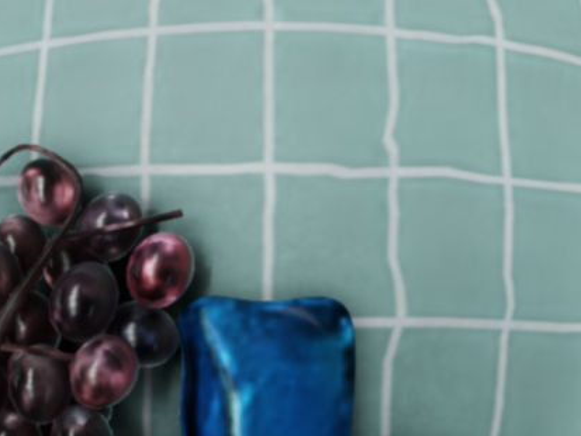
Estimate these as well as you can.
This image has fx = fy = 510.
<question>Range to the blue snack packet at 252,425?</question>
<answer>5.5 inches</answer>
<question>How far does the surface at 242,173 lie from the point of view of this shot?</question>
<answer>6.2 inches</answer>
<question>How far apart, point to point, are the surface at 242,173 and the dark red grapes at 16,355?</question>
<answer>3.5 inches</answer>
<question>If I'm looking through this camera, how far away is the dark red grapes at 16,355?</question>
<answer>5.3 inches</answer>
<question>Report the depth value at the surface at 237,400.</question>
<answer>5.5 inches</answer>
<question>Depth to the surface at 308,127, please.</question>
<answer>6.3 inches</answer>
<question>The surface at 213,94 vs the surface at 64,319: how much deeper into the scene is the first?</question>
<answer>1.5 inches</answer>
